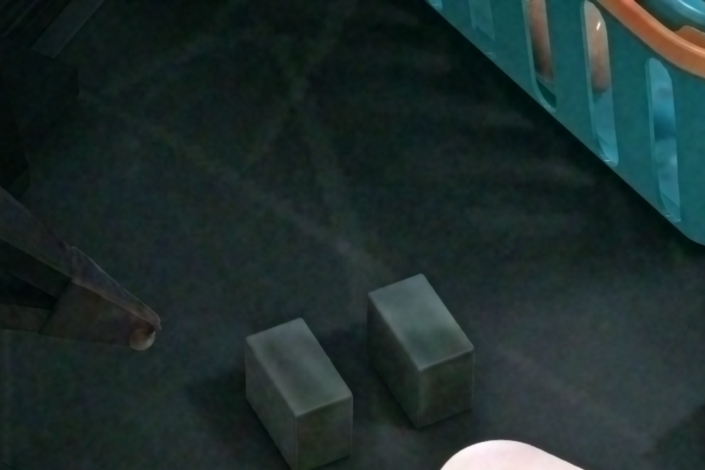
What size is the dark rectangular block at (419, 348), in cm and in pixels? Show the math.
Physical size ~ 4.7 cm
Endpoints: (379, 288), (461, 411)
Apparent size = sqrt((461 - 379)**2 + (411 - 288)**2) = 148 px
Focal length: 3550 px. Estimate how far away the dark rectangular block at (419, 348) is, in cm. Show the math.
Distance = focal length * physical size / apparent size = 3550 * 4.7 / 148 = 112.7 cm
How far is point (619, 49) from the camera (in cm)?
113.2
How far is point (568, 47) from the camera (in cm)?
116.3
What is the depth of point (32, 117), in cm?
117.2
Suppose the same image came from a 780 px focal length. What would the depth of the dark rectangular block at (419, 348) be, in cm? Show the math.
Distance = focal length * physical size / apparent size = 780 * 4.7 / 148 = 24.8 cm
